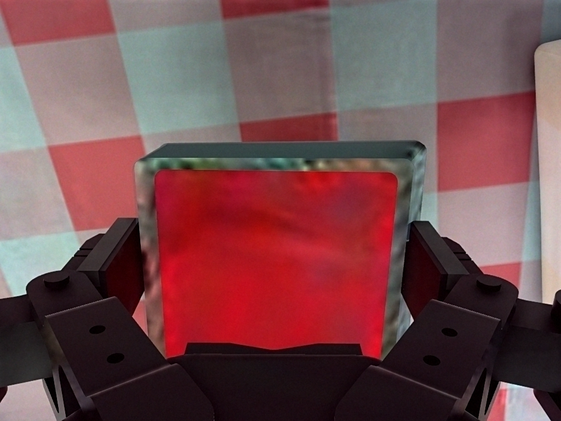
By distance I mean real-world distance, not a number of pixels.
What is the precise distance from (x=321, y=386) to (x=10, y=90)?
0.183 m

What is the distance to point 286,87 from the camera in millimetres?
203

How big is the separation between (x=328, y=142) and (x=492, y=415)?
0.219m

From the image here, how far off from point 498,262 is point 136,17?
0.191m

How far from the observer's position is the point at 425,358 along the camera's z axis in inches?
3.02

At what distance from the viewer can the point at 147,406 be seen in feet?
0.204

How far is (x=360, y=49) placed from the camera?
0.646 ft

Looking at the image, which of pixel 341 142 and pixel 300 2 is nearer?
pixel 341 142

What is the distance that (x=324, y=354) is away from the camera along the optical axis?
0.087 metres

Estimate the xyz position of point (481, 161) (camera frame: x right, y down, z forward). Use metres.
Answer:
(0.086, -0.021, 0.217)

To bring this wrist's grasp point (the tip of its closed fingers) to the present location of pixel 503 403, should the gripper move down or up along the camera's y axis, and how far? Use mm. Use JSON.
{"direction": "down", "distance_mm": 95}

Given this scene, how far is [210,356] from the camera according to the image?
0.280 feet

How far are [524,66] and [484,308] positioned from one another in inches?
5.48

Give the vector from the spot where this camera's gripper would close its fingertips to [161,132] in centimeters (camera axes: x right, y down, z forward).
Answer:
(-4.7, -4.3, 5.4)

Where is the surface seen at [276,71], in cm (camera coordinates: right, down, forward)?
(-0.1, -5.5, 20.0)

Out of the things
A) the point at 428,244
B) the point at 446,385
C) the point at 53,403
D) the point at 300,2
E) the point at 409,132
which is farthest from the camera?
the point at 409,132

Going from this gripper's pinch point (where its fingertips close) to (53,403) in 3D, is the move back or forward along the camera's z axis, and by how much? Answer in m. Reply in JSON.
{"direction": "back", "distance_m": 0.055}

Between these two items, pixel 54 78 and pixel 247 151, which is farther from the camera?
pixel 54 78

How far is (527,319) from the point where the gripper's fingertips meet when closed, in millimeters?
74

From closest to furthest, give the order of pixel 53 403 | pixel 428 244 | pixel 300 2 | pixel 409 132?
pixel 53 403 → pixel 428 244 → pixel 300 2 → pixel 409 132

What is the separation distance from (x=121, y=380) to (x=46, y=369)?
0.151ft

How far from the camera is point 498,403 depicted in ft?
0.909

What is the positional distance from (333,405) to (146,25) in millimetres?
164

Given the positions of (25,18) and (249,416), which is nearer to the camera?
(249,416)

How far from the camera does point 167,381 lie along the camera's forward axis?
66 mm

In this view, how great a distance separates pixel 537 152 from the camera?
216 mm

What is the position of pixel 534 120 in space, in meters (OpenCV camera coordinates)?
(0.106, -0.037, 0.210)
